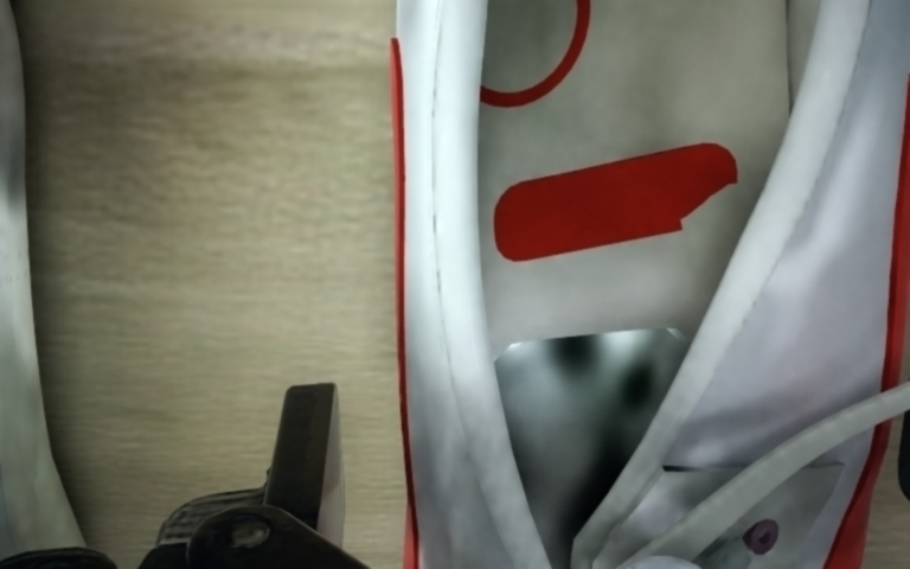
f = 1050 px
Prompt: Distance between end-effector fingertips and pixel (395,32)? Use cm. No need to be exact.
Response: 7 centimetres

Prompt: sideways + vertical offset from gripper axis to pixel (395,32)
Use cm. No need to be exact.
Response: 3 centimetres left, then 5 centimetres up

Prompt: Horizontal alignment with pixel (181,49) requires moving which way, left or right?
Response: Left

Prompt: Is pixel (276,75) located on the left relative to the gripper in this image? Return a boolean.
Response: True

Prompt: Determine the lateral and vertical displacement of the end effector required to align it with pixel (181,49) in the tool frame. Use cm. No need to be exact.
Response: 7 centimetres left, then 5 centimetres up

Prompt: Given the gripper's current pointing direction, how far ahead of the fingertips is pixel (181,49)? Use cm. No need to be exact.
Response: 2 centimetres

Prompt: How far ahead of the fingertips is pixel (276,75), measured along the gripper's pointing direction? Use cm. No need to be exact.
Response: 2 centimetres

